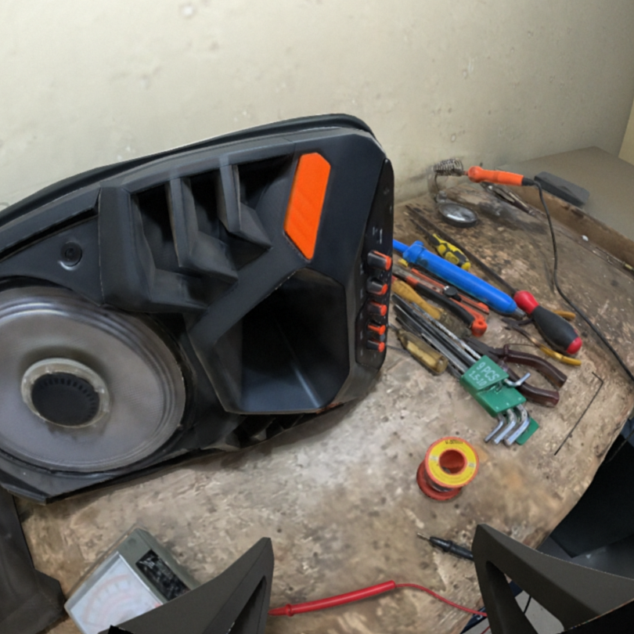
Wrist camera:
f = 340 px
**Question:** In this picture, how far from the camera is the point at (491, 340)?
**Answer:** 15.0 inches.

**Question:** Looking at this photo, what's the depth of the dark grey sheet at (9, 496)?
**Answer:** 9.9 inches.

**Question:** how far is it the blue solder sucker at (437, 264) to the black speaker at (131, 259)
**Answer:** 15.8 inches.

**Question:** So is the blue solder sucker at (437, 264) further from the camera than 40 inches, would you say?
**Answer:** Nope.

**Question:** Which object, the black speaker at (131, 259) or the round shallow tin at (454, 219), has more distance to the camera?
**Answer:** The round shallow tin.

